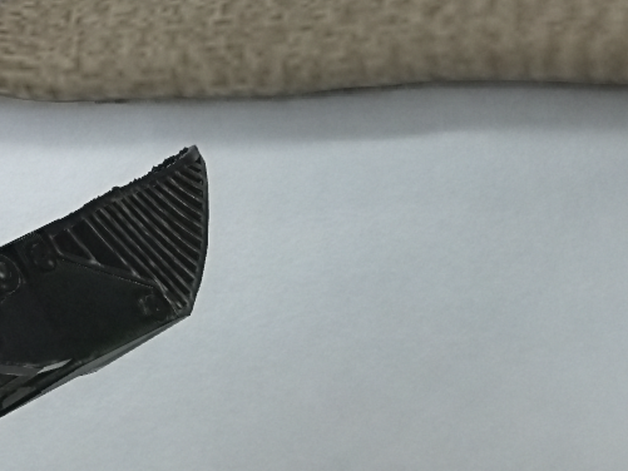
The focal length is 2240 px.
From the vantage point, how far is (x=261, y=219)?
0.522 m

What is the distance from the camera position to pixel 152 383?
0.508m

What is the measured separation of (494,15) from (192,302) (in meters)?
0.133

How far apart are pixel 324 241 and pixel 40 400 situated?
74 millimetres

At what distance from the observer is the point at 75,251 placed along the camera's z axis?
0.397 m

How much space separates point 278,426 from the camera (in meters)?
0.493

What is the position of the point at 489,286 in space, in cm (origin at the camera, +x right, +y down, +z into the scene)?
(3.9, 1.1, 49.7)

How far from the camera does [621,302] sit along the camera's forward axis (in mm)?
486

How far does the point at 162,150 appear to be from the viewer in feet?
1.772

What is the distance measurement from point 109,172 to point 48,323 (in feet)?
0.536

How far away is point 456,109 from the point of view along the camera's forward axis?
0.523m

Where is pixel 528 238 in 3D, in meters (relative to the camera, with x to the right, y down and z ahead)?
(0.048, 0.001, 0.500)

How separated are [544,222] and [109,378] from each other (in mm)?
105

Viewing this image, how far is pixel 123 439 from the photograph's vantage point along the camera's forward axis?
50.3 cm

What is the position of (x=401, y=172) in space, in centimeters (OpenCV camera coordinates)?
(2.0, -1.5, 51.8)

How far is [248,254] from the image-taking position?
518 millimetres
